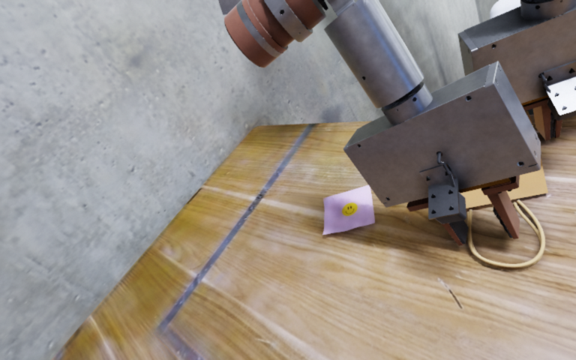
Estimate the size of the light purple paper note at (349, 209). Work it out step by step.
True span: about 7.6 cm
Endpoints: (324, 216), (372, 203)
Span in the image = sqrt((372 - 324)^2 + (216 - 203)^2) = 50 px
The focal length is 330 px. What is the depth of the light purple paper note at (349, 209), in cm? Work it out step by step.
Depth = focal length * true span / span in the image = 330 * 7.6 / 50 = 50.2 cm
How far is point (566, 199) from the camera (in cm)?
33.8
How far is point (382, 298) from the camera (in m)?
0.367
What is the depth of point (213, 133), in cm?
80.3
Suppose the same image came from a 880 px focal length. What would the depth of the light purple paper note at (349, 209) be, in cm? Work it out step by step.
Depth = focal length * true span / span in the image = 880 * 7.6 / 50 = 133.8 cm
